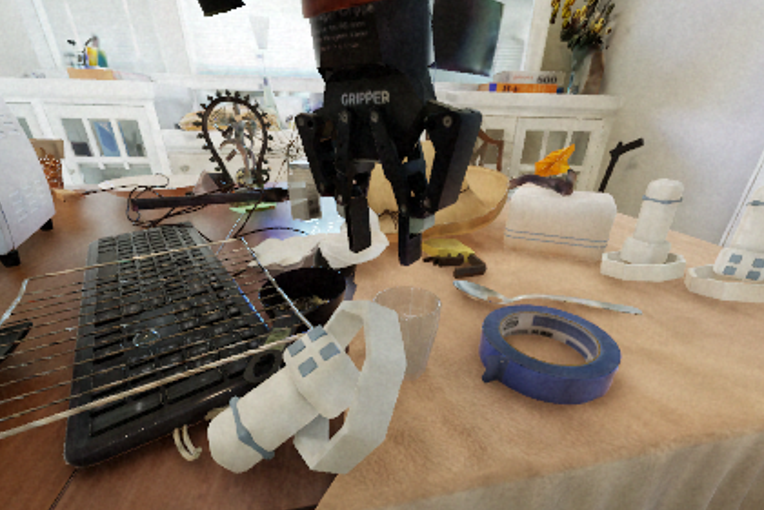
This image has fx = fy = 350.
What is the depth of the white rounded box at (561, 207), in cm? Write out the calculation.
True size ≈ 11.2 cm
Endpoints: (554, 256), (566, 176)
Size in pixels = √((566 − 554)² + (256 − 176)²) = 81 px
Distance = focal length × true size ÷ size in pixels = 350 × 11.2 ÷ 81 = 48.4 cm
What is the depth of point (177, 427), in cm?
22.3
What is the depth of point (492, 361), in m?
0.267
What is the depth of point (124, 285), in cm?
37.4
